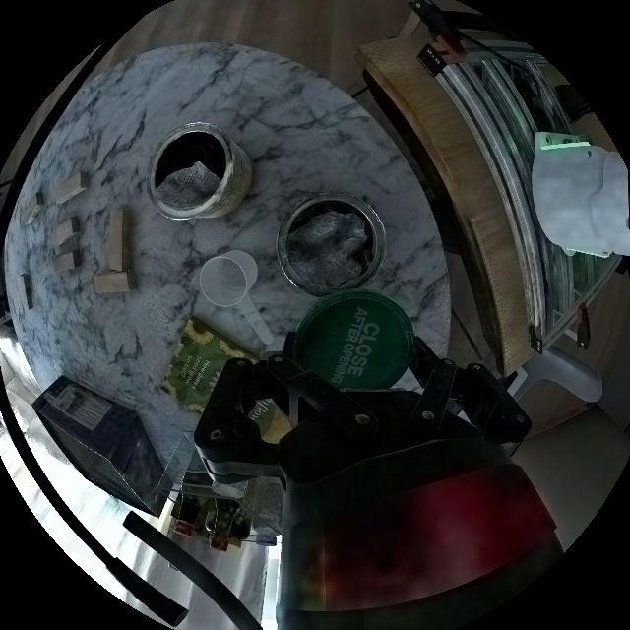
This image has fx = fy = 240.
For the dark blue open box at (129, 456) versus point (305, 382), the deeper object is the dark blue open box at (129, 456).
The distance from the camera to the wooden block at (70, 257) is 20.7 cm.
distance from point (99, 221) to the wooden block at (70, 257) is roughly 8.0 cm
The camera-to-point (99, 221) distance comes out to 20.8 cm.
